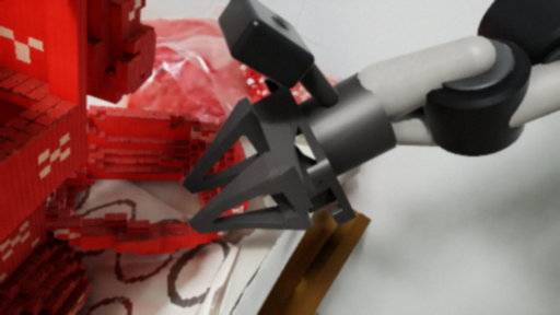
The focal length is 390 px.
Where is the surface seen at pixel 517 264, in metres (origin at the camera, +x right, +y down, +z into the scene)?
(0.472, 0.212, 0.780)

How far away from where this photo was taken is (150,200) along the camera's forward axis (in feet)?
1.18

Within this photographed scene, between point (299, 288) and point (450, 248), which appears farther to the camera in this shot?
point (450, 248)

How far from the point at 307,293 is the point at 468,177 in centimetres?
37.7

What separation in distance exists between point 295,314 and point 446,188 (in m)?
0.39

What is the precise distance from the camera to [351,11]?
73.0 cm

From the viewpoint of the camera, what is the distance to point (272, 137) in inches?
9.55

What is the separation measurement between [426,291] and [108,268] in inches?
32.20

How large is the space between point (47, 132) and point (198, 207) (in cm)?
21.3

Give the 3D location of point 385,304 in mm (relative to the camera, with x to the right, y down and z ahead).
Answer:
(270, 377, 1007)

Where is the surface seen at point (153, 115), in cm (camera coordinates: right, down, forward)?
(-11.9, -4.0, 37.0)

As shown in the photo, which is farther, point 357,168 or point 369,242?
point 369,242

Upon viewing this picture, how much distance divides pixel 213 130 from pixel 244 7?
0.655ft

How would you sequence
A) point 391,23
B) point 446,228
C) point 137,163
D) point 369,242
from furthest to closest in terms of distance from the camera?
point 369,242
point 446,228
point 391,23
point 137,163

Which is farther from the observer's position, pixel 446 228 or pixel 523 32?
pixel 446 228

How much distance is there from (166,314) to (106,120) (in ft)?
0.58

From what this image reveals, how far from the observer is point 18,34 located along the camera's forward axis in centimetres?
17.7

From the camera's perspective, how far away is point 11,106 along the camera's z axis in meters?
0.20

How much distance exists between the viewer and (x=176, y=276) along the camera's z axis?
1.013 feet

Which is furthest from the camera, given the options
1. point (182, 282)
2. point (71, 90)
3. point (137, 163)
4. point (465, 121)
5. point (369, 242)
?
point (369, 242)

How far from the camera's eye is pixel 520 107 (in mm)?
217

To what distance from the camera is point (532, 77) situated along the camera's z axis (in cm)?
21.7

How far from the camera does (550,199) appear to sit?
697mm
